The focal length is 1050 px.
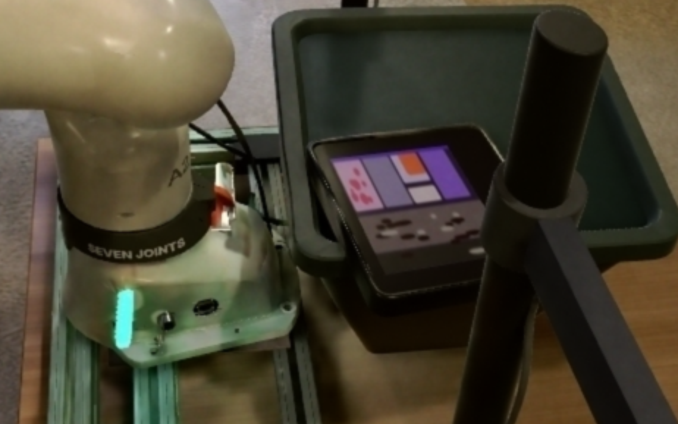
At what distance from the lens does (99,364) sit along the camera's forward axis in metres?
1.030

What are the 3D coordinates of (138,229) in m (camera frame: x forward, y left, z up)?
(0.894, 0.168, -0.015)

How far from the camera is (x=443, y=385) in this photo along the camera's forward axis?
3.414ft

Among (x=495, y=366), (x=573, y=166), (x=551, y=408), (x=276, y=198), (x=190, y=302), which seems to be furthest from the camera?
(x=276, y=198)

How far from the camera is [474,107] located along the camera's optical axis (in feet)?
3.203

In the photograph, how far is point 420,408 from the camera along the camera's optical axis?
40.12 inches

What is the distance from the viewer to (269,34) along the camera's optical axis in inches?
102.31

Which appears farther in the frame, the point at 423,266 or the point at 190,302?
the point at 190,302

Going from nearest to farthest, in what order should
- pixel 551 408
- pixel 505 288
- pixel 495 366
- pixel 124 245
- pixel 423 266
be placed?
pixel 505 288 < pixel 495 366 < pixel 423 266 < pixel 124 245 < pixel 551 408

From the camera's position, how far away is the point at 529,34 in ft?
3.507

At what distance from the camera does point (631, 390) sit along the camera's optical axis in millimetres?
453

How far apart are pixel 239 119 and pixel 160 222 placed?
4.878 ft

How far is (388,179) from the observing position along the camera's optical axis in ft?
2.829

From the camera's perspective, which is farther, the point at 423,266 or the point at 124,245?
the point at 124,245

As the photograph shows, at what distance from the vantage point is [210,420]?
0.998 metres

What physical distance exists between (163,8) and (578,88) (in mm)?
336

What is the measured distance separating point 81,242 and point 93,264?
2.7 centimetres

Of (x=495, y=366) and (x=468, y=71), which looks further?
(x=468, y=71)

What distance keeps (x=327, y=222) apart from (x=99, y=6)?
25.8 cm

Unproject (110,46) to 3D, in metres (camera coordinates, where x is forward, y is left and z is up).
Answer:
(0.701, 0.150, 0.109)

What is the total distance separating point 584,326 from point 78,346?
2.080ft

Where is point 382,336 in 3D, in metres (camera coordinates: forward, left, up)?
(1.009, -0.042, -0.120)

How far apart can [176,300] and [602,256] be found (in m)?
0.379
